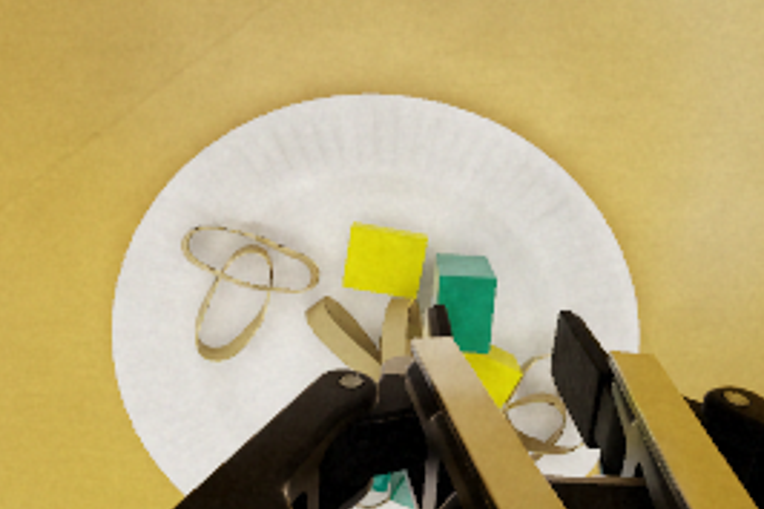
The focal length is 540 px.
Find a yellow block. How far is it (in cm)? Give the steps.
Position in the image: (394, 257)
Edges: (348, 254), (421, 266)
Apparent size = √((421 − 348)² + (266 − 254)²) = 74 px
Physical size ≈ 3.2 cm
Depth = focal length × physical size / apparent size = 540 × 3.2 / 74 = 23.4 cm
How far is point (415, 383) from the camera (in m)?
0.117
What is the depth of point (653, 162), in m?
0.231
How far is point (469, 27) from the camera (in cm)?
21.6
